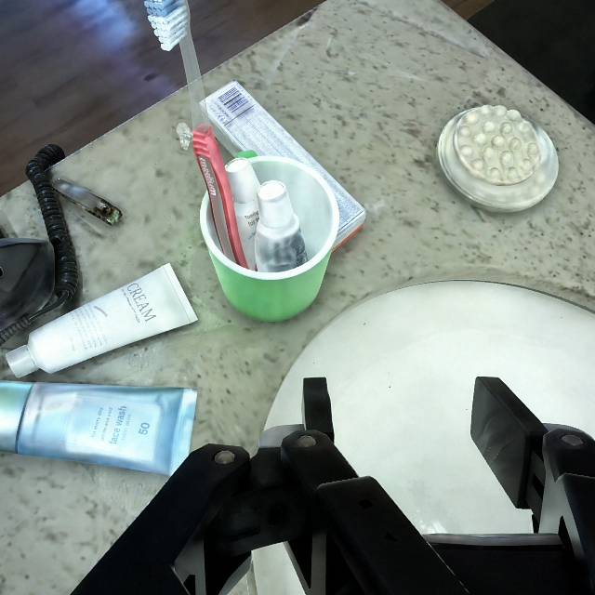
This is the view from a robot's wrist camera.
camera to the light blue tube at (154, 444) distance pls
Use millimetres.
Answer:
319mm
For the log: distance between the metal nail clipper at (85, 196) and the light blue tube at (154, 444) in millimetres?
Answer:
180mm
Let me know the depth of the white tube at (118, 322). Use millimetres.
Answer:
331mm
